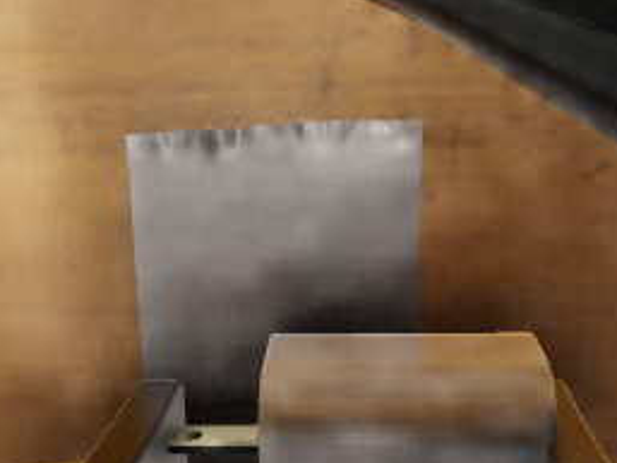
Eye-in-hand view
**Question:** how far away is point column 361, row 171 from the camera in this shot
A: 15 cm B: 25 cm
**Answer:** A

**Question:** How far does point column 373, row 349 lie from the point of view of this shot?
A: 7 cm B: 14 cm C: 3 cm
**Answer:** B

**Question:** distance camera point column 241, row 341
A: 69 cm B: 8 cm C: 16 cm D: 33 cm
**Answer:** C

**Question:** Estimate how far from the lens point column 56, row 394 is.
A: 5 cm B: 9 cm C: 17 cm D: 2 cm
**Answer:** C

